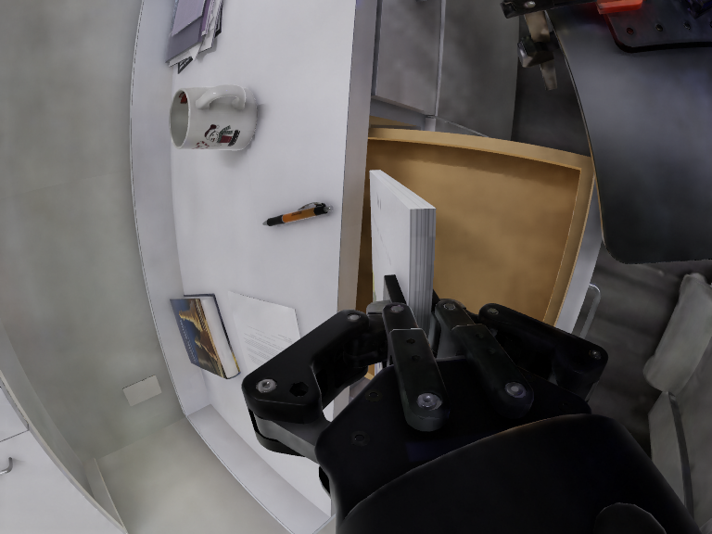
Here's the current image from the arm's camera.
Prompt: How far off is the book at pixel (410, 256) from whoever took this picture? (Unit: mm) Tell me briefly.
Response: The estimated depth of the book at pixel (410, 256) from the camera is 127 mm.

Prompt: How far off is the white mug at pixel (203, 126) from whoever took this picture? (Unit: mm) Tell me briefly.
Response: The estimated depth of the white mug at pixel (203, 126) from the camera is 349 mm.

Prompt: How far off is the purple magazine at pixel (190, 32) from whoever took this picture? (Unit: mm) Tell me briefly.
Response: The estimated depth of the purple magazine at pixel (190, 32) from the camera is 440 mm.

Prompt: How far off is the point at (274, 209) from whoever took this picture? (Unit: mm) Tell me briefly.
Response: The estimated depth of the point at (274, 209) from the camera is 426 mm.

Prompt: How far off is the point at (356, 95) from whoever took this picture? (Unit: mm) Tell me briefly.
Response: The estimated depth of the point at (356, 95) from the camera is 309 mm.

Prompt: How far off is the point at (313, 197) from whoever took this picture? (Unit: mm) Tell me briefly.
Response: The estimated depth of the point at (313, 197) from the camera is 371 mm.

